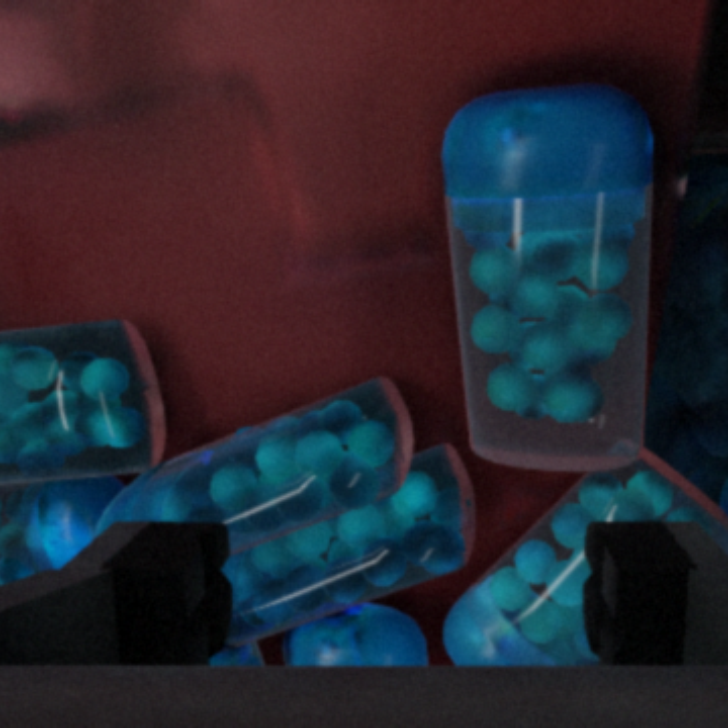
How big is the sideways gap from the hand to the filled capped tube at (534, 367), and which way in cm? Number only. Use signs: + is right. -> 2.2
Give the two-axis move, ignoring depth, that centers the gripper on point (569, 191). Report lengths in cm. Number only. Count right and up as positive. -> (2.6, 5.4)
What distance is point (298, 654) from the robot's fingertips in cm? Number only. -> 8.4
After a 2 cm push forward along its pointing axis, is the end effector still shy of the filled capped tube at (534, 367)? Write 1 for yes and 0 for no. -> 1
How much does the wrist need to advance for the fingertips to be even with point (569, 191) in cm? Number only. -> 2.3
Up or down, in the image from the gripper's camera, to point the fingers at the filled capped tube at (534, 367)? -> up
